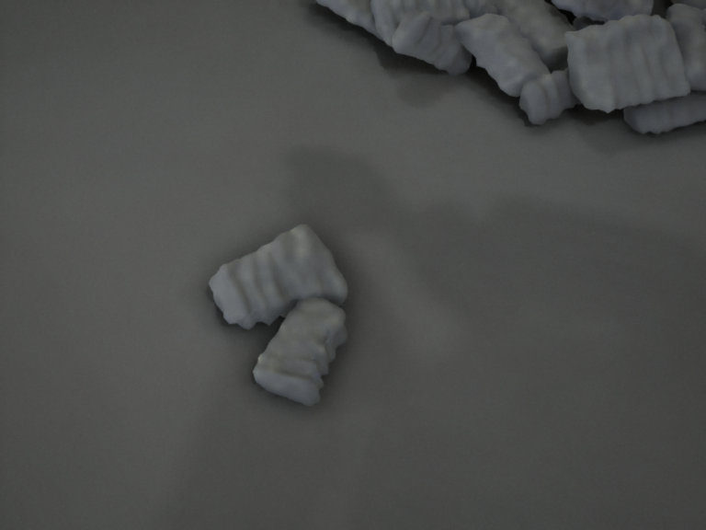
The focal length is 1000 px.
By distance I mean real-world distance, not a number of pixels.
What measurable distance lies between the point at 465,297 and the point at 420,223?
2.2 cm

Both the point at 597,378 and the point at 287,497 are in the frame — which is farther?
the point at 597,378

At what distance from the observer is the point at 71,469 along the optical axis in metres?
0.191

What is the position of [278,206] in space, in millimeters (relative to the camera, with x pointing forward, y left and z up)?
(230, 17, 13)

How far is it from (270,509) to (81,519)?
1.39 inches

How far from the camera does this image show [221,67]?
0.824 ft

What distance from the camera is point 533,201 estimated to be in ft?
0.786

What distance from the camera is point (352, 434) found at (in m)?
0.202

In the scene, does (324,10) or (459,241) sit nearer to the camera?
(459,241)

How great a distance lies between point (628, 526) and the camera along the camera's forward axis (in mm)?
198

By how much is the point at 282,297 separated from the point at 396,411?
33 millimetres

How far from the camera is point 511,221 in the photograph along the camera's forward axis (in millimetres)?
236

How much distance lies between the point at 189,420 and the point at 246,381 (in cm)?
1.4

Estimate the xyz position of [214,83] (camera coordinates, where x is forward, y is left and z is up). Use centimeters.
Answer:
(24.8, 3.4, 4.5)

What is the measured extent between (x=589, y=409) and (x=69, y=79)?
0.145 metres

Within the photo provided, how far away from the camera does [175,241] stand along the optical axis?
22.2 cm

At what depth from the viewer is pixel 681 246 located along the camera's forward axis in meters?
0.238

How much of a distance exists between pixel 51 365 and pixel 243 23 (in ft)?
0.349

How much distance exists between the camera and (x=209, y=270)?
0.718 ft

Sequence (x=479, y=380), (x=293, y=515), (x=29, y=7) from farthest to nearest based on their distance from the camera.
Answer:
(x=29, y=7) > (x=479, y=380) > (x=293, y=515)

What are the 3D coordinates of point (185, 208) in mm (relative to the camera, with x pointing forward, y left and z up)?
(227, 38, 13)

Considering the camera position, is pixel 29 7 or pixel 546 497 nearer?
pixel 546 497

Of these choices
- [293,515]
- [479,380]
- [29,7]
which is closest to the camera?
[293,515]
